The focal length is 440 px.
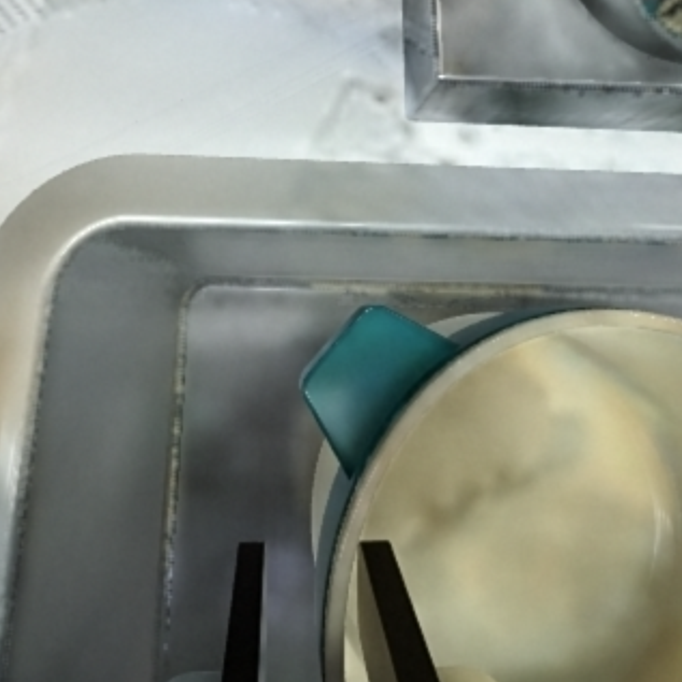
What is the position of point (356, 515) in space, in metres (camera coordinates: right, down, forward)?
(0.001, 0.028, 0.100)

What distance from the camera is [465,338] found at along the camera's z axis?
10.8 cm

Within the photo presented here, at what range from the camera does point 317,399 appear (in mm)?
100

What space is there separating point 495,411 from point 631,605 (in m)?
0.067

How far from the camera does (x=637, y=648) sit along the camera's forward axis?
7.05 inches

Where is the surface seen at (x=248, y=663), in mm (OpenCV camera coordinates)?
(-18, 48, 93)

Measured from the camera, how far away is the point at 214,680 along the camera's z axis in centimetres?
9.4

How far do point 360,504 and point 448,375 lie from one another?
30 millimetres

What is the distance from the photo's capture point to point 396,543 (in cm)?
16.4

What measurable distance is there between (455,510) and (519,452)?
2.8cm

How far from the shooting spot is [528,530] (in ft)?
0.561

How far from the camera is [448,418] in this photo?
0.162 metres

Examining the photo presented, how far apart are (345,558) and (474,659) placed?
0.093 m

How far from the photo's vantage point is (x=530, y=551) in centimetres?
17.2

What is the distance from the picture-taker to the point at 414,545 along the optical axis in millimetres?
165

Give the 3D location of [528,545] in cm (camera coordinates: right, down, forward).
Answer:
(5.3, 5.3, 17.2)

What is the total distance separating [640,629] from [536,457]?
2.15 inches
